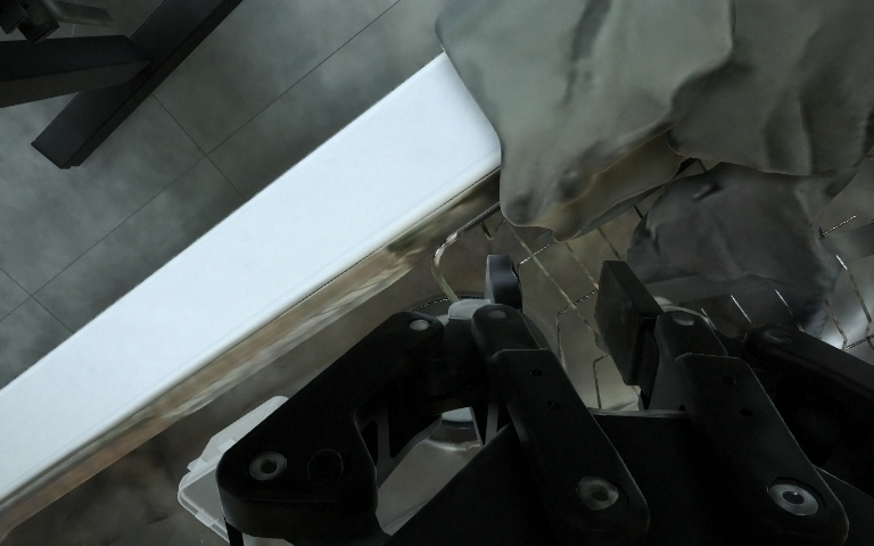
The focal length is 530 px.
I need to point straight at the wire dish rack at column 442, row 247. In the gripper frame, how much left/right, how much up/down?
left by 37 millimeters, down by 30 millimeters
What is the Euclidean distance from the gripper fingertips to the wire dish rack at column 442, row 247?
118 millimeters
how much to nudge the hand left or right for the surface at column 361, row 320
left by 118 millimeters
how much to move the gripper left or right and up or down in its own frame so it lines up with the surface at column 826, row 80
right by 129 millimeters, up by 55 millimeters
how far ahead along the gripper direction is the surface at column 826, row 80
92 millimeters
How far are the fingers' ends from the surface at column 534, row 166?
91 millimeters
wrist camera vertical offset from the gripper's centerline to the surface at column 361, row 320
down by 180 millimeters
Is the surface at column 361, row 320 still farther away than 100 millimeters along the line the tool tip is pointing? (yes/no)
yes
